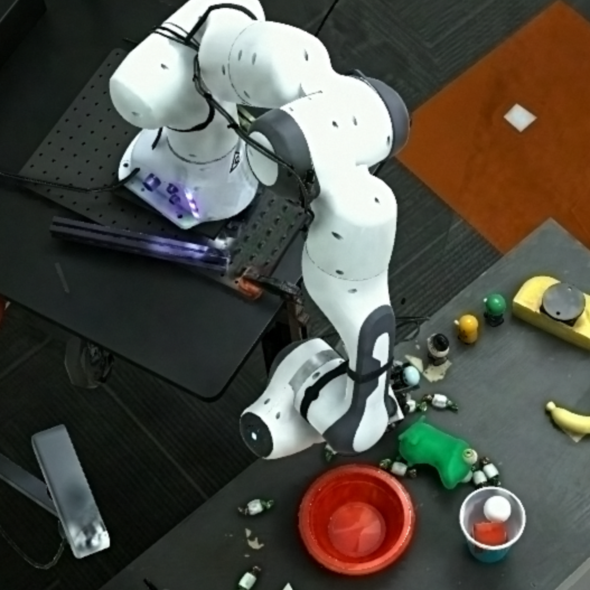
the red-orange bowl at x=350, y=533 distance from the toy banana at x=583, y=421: 1.3 ft
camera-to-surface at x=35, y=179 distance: 8.1 ft
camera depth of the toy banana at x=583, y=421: 7.9 ft
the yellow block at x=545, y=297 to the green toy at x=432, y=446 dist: 1.0 ft
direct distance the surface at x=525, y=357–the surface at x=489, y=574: 1.2 ft
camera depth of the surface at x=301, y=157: 6.0 ft
